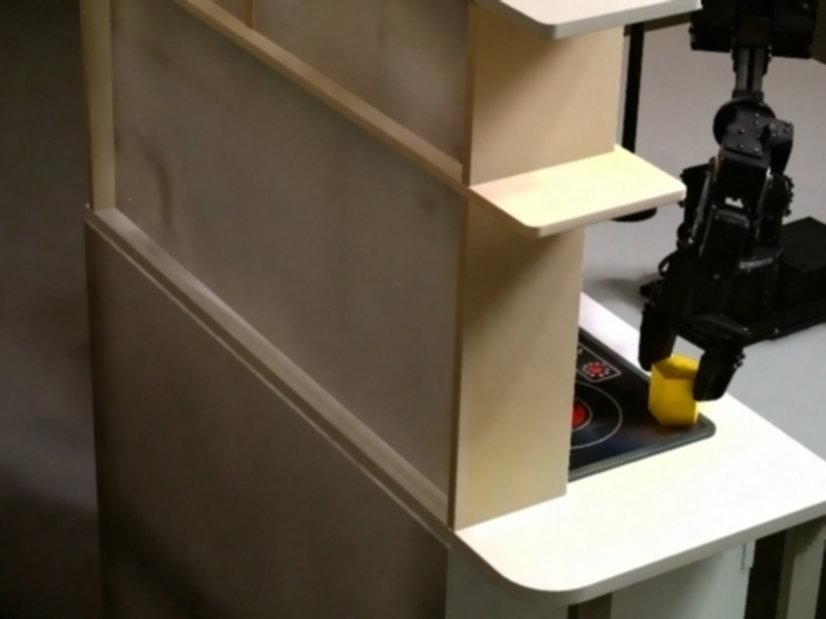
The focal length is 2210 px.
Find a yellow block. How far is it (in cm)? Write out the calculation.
Pixel: (666, 405)
Edges: (674, 354), (674, 425)
Apparent size = 425 - 354 = 71 px
True size ≈ 5.4 cm
Distance from the camera = focal length · true size / apparent size = 2210 · 5.4 / 71 = 168.1 cm
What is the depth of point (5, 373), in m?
2.826
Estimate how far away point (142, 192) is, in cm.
192.6
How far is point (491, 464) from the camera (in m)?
1.530
